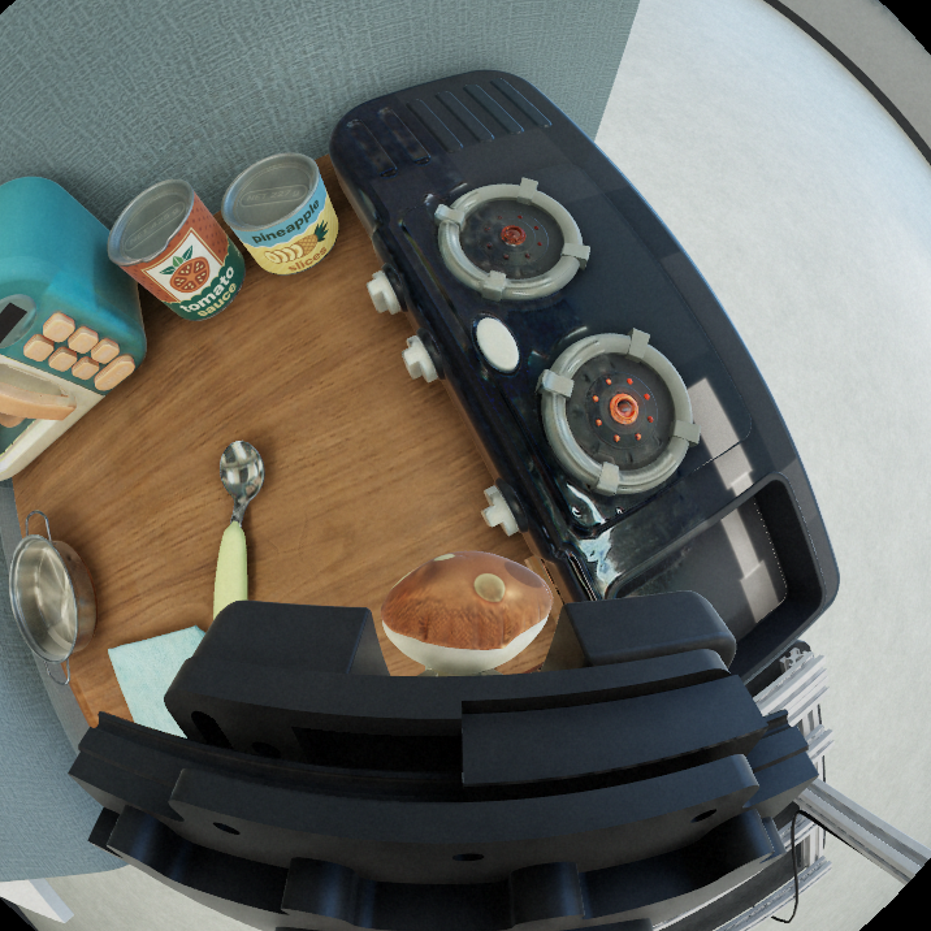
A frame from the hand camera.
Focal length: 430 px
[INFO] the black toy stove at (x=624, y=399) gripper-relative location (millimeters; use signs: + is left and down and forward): (-82, -81, 87)
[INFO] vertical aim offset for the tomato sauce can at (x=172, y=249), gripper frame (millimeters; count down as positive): -168
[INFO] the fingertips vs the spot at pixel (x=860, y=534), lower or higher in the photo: lower
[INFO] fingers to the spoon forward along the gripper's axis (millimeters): 81
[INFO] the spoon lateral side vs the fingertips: left
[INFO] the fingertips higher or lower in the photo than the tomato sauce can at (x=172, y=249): lower
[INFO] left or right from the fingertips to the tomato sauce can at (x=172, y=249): left
